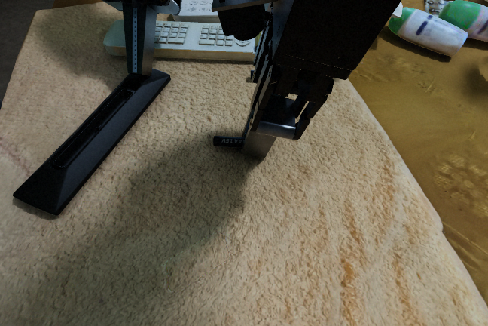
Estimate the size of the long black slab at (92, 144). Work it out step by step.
Actual size ≈ 17.4 cm
Opposite edges: (33, 206), (163, 72)
Size in pixels = √((163 − 33)² + (206 − 72)²) = 187 px
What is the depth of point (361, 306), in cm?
19.9
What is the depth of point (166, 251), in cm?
21.6
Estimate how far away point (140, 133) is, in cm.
27.6
